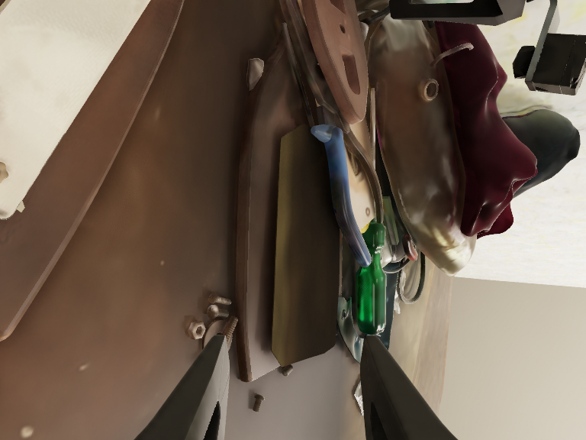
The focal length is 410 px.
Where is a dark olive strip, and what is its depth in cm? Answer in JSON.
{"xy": [317, 237], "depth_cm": 28.4}
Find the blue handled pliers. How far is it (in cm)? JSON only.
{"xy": [339, 127], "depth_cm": 29.2}
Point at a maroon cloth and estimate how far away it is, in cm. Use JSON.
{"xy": [490, 210], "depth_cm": 36.9}
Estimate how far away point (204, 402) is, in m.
0.080
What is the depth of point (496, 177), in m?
0.345
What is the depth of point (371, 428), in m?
0.094
